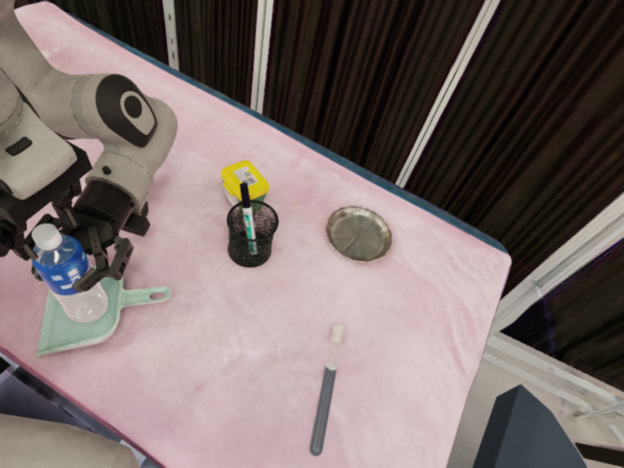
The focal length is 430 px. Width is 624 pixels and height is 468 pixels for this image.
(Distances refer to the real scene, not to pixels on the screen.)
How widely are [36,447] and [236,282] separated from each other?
0.520 metres

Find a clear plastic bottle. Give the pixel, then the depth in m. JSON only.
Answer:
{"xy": [58, 264], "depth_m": 0.569}

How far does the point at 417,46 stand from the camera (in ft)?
3.600

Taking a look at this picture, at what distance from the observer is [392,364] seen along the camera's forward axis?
746 mm

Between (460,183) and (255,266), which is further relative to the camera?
(460,183)

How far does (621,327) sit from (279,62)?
1.166m

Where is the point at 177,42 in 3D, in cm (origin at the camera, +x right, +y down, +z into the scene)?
(-50.5, -71.8, 162.2)

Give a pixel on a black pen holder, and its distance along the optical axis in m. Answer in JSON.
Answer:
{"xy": [238, 255], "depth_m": 0.788}

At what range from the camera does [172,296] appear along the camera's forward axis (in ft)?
2.477

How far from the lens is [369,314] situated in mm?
793

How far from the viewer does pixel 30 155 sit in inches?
14.99

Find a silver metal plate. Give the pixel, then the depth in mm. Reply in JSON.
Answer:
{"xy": [357, 235], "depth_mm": 892}

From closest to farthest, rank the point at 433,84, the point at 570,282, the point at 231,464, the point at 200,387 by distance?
the point at 231,464 < the point at 200,387 < the point at 570,282 < the point at 433,84

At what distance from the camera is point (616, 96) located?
0.796 metres

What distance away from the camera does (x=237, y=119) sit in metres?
1.025

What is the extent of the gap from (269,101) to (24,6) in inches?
27.31

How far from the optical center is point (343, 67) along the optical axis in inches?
47.31

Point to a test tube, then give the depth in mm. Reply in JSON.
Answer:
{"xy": [318, 431], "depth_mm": 648}

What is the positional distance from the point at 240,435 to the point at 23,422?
40.0 cm

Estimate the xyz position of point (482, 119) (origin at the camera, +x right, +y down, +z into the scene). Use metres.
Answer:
(0.413, -0.277, 1.048)
